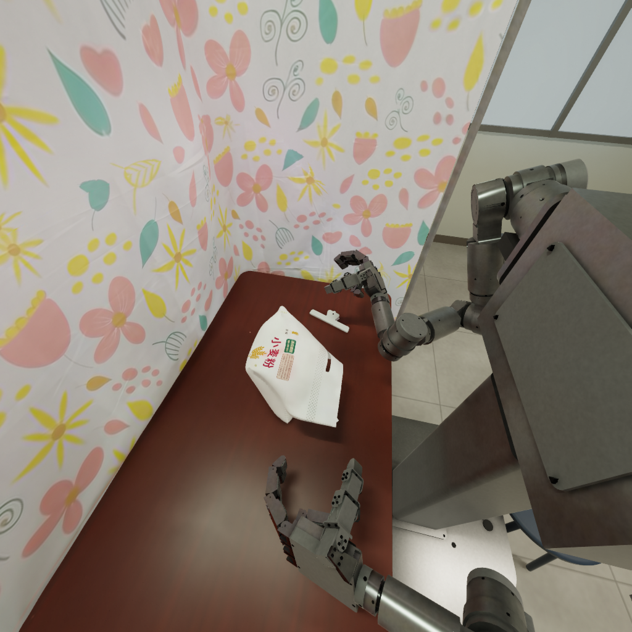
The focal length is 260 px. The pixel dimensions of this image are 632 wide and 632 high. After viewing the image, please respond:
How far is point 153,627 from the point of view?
1.428ft

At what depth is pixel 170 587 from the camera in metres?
0.47

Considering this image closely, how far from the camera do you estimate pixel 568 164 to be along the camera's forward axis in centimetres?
47.5

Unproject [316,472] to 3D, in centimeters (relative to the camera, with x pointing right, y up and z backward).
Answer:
(0.1, -35.3, -59.6)

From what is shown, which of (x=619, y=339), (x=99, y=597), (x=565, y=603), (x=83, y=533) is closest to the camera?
(x=619, y=339)

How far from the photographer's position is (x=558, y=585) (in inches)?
40.09

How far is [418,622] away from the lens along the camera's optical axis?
0.31m

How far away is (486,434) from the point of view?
405mm

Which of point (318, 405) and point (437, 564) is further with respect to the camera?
point (437, 564)

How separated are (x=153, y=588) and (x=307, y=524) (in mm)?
324

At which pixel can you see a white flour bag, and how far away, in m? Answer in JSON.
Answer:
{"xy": [297, 365], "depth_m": 0.598}

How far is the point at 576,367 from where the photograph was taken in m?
0.25

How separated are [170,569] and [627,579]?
1.69 meters

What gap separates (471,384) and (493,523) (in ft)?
2.98

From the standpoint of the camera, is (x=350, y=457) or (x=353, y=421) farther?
(x=353, y=421)

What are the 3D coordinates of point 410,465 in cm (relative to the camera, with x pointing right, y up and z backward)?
(25.6, -40.5, -71.5)

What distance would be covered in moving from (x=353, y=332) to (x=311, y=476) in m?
0.44

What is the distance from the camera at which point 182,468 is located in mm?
592
